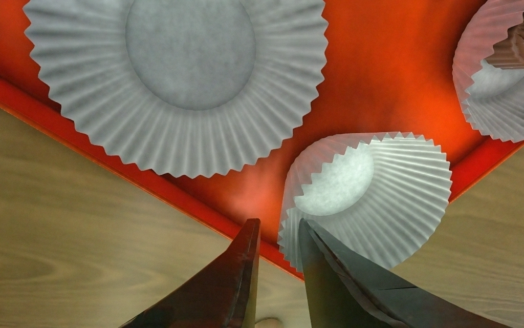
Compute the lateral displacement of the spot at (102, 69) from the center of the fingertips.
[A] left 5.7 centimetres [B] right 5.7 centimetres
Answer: [A]
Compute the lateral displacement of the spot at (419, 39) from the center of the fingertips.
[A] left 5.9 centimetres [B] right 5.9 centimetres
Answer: [B]
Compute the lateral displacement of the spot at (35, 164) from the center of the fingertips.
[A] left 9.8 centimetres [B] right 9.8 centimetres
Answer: [A]
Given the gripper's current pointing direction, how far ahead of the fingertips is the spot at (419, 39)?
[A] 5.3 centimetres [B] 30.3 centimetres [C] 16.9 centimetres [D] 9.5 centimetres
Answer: [A]
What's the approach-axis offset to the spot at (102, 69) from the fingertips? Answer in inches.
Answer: 0.6 inches
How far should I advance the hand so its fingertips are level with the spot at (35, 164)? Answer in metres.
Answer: 0.013 metres
